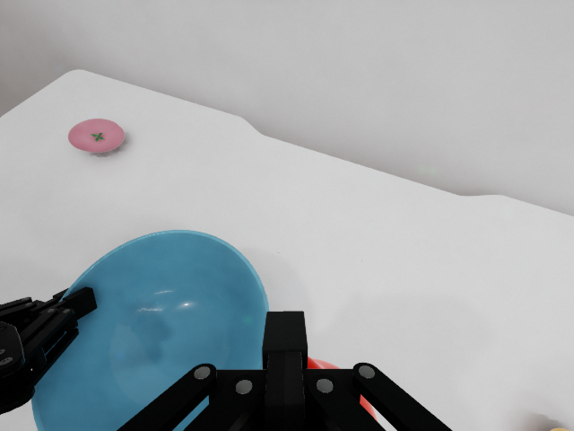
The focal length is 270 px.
greater camera distance (the point at (192, 153), the point at (424, 222)) = point at (192, 153)
lens-to-pink tomato at (92, 133) distance (millimetres) = 387
excess range of the point at (377, 162) relative to the point at (271, 233) (millimetres) = 96
depth of the point at (371, 366) (millimetres) = 61
camera range to the point at (282, 338) (millimetres) = 71
the point at (535, 121) depth estimate (millimetres) = 304
Distance (the pink tomato at (92, 133), the point at (424, 222)) (millimetres) = 482
